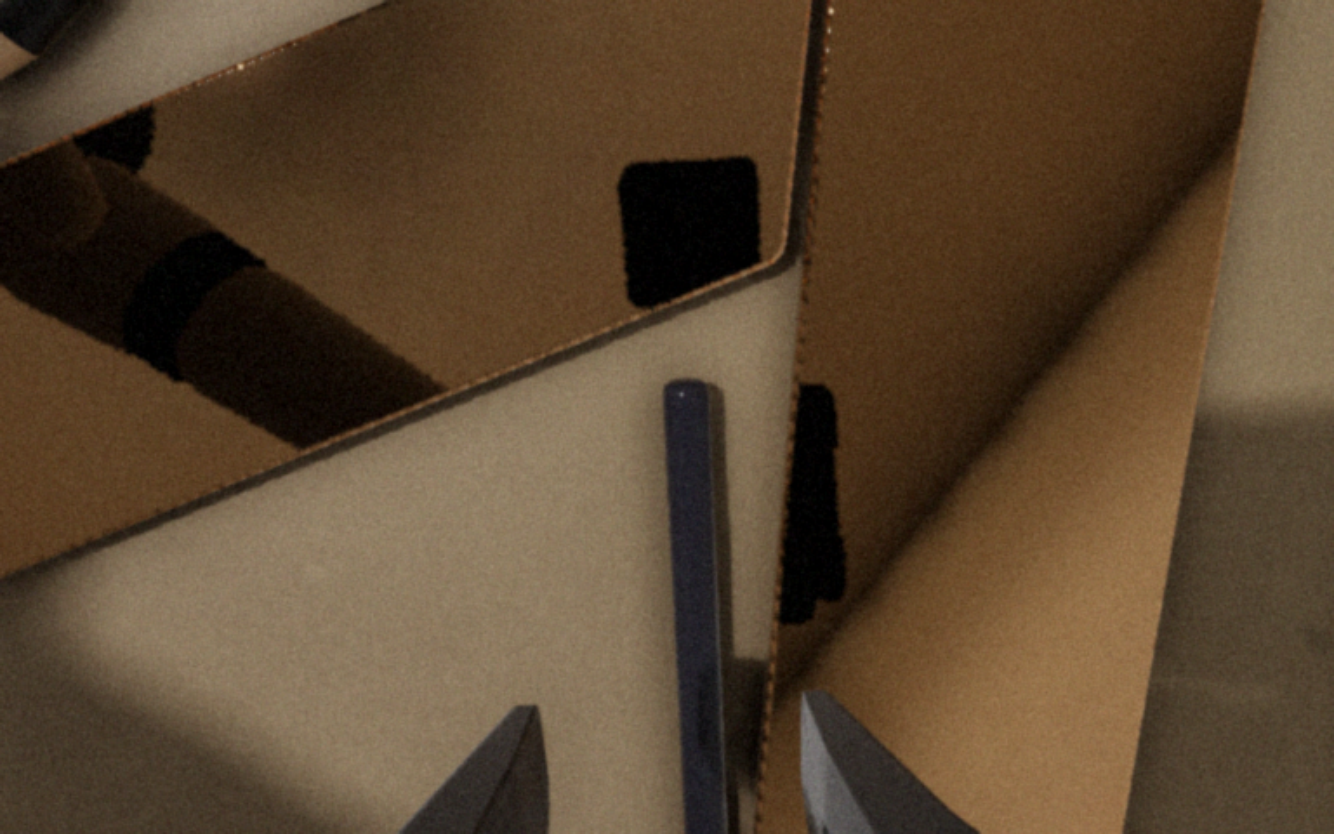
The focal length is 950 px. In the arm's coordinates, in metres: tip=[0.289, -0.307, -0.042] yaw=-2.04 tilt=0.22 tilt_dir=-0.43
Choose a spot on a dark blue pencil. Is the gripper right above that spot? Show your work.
Dark blue pencil: pixel (700, 725)
Going straight down, the gripper lands at: (672, 596)
Gap right in the picture ≈ 0.003 m
Gap up in the picture ≈ -0.020 m
Picture right, in the arm's axes = (cos(yaw), sin(yaw)) = (cos(-2.04), sin(-2.04)) = (-0.452, -0.892)
Picture up, in the arm's axes = (-sin(yaw), cos(yaw)) = (0.892, -0.452)
Move = gap right × picture right + gap up × picture up = 0.003 × (-0.452, -0.892) + (-0.020) × (0.892, -0.452) = (-0.019, 0.006) m
Goal = tip + move = (0.289, -0.307) + (-0.019, 0.006) = (0.270, -0.301) m
Distance to move = √((-0.019)² + 0.006²) = 0.01992 m
Lined up (within 0.02 m)? 0.01992 < 0.02, so yes
